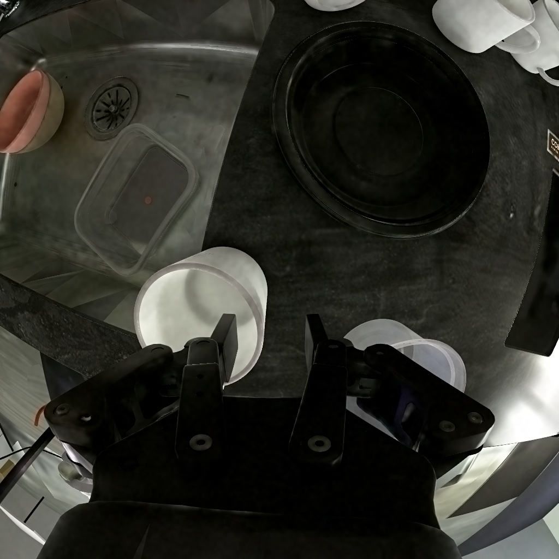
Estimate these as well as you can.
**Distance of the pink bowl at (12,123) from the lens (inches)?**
10.3 inches

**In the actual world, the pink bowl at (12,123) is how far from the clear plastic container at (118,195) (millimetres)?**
297 millimetres

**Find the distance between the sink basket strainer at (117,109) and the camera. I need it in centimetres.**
33.7 centimetres

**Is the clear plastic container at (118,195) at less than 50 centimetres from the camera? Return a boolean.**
true

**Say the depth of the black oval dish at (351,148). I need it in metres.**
0.201 metres

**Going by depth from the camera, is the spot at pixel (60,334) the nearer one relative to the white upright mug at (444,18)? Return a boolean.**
false

